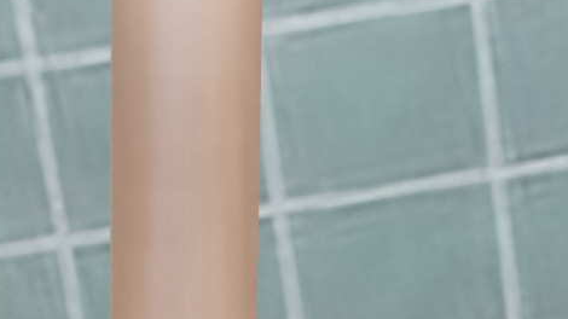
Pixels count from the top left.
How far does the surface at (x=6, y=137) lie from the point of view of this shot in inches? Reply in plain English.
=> Somewhere near 11.3 inches.
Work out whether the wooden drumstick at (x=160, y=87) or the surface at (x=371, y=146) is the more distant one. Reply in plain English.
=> The more distant is the surface at (x=371, y=146).
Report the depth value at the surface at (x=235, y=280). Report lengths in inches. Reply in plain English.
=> Around 5.4 inches.
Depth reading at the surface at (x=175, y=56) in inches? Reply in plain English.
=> I'd estimate 5.2 inches.
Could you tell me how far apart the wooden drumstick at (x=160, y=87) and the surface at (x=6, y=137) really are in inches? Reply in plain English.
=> Estimated: 6.4 inches.
